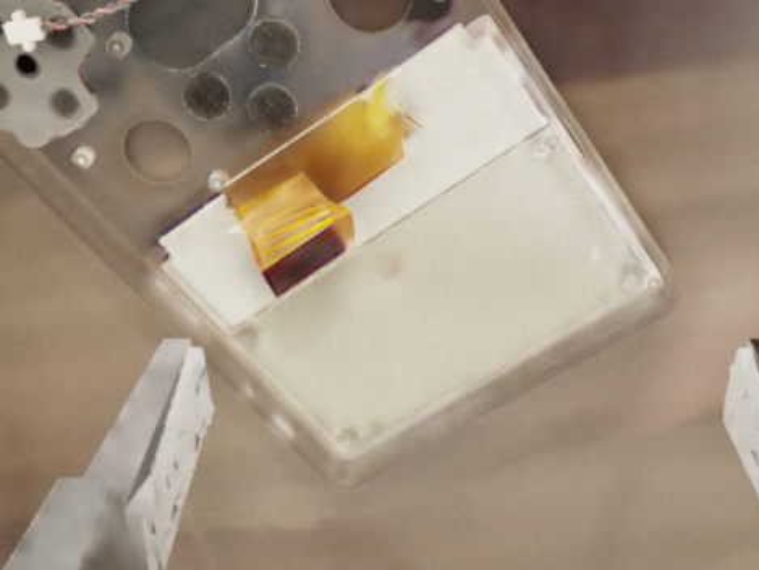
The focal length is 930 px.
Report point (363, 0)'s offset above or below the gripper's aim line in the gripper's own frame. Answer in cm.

Up by 5.3 centimeters.

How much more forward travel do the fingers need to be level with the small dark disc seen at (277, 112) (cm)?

3.3 centimeters.

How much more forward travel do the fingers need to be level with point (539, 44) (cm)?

3.9 centimeters.

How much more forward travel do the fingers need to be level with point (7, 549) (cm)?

4.1 centimeters.

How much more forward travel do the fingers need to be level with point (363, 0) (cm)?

3.9 centimeters.

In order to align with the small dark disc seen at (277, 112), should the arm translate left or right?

Left.

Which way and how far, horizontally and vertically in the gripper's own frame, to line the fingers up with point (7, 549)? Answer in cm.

Left by 10.8 centimeters and down by 7.7 centimeters.

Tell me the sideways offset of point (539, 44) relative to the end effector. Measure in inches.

Right by 0.5 inches.

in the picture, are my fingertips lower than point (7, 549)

No.

